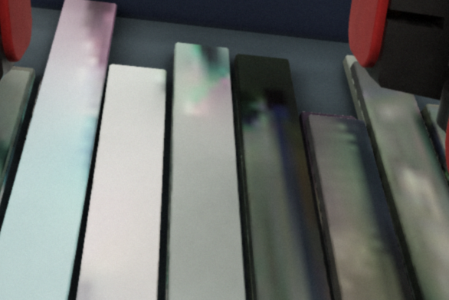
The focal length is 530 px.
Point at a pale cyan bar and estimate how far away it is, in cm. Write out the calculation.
Pixel: (39, 199)
Edge pixels: (23, 149), (90, 167)
Size in pixels = sqrt((90 - 23)^2 + (167 - 149)^2) = 69 px
Physical size: about 2.5 cm
Distance = focal length * physical size / size in pixels = 530 * 2.5 / 69 = 19.2 cm
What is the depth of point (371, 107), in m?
0.226
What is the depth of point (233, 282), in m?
0.167
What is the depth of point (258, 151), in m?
0.202
